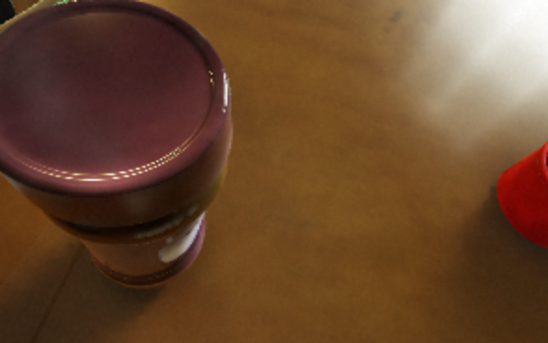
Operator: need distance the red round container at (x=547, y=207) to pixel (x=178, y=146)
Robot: Approximately 18.8 cm.
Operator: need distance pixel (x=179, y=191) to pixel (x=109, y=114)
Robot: Approximately 2.0 cm.
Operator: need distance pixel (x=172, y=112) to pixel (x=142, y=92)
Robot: Approximately 0.8 cm.
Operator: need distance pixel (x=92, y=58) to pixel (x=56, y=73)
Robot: Approximately 0.7 cm.
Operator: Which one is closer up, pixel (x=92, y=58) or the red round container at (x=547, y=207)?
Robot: Pixel (x=92, y=58) is closer.
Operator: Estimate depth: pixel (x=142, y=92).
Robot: It's 7.6 cm away.
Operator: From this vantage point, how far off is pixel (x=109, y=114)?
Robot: Pixel (x=109, y=114) sits about 7.3 cm away.
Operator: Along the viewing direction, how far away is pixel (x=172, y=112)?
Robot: Around 7.5 cm.
